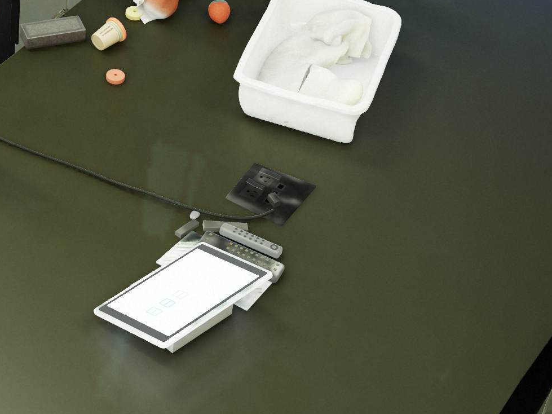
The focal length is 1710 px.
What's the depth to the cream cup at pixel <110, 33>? 3.44 meters
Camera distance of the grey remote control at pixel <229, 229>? 3.10 meters
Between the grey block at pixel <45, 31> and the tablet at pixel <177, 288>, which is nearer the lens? the tablet
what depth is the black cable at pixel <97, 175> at 3.17 meters
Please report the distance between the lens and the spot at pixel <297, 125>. 3.33 meters
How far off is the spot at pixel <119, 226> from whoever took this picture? 3.09 meters
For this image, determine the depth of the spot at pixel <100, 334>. 2.90 meters
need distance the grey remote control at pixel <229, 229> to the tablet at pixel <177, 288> 0.23 meters
